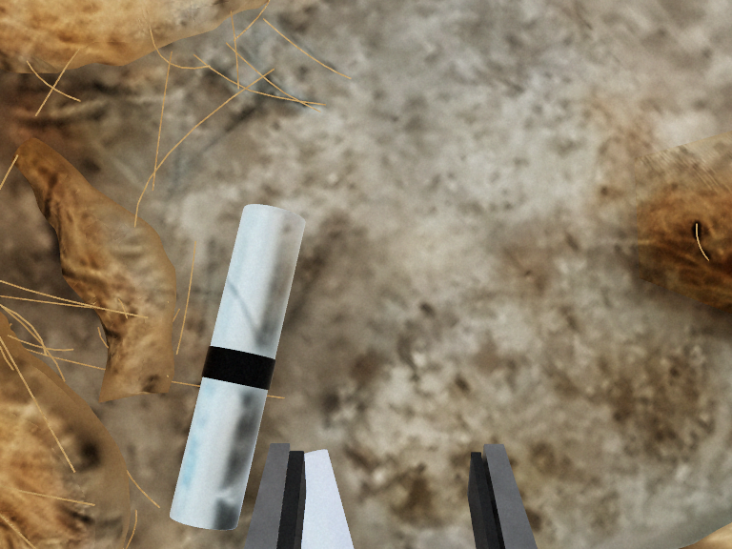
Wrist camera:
- How far is the spot at pixel (236,391) located from the white cylinder at (216,441) (mm)? Answer in JSON.
- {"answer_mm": 14}
- How far away from the viewer does the white cylinder at (216,441) sit (mm)? Answer in JSON.
- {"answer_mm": 194}
- ok so the spot at pixel (274,548) and the spot at pixel (160,379), which one is further away from the camera in this shot
Answer in JSON.
- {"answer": "spot at pixel (160,379)"}
- what depth is the spot at pixel (46,204) at
Give it in mm. Answer in JSON.
- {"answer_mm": 205}
- In three-dimensional space, how far apart are the spot at pixel (71,391) and the spot at pixel (160,379) (mm)? Answer in JSON.
- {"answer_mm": 25}
- In three-dimensional space, how far apart are the spot at pixel (46,204) and the spot at pixel (126,392) (mm)? Answer in JSON.
- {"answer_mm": 58}
- Which is closest to the camera between the spot at pixel (725,537) and the spot at pixel (71,391)? Answer in JSON.
- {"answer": "spot at pixel (71,391)"}
- the depth at the spot at pixel (236,391) (mm)? Answer in JSON.
- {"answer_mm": 197}
